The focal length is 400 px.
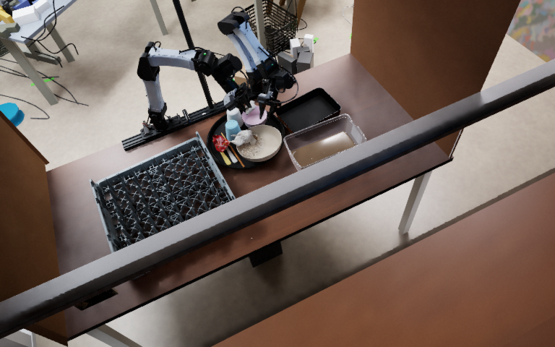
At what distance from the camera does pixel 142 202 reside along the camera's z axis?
5.571ft

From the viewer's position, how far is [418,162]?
66.62 inches

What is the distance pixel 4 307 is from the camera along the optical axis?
1.080 meters

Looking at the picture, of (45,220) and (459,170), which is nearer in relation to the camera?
(45,220)

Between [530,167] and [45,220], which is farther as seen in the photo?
[530,167]

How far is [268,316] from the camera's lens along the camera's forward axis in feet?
6.916

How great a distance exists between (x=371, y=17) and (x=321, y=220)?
0.950 meters

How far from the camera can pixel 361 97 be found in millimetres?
1935

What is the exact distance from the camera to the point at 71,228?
1.655 meters

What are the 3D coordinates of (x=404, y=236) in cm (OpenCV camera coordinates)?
(72.9, 36.3, 229.7)

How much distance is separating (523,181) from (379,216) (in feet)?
3.003

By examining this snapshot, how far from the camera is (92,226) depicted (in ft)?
5.420

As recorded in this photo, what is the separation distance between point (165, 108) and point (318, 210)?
83.1 centimetres

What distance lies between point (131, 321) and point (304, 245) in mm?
1034

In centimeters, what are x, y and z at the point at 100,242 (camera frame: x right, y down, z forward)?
(-71.3, 27.7, 160.6)

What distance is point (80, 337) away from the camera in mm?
2132
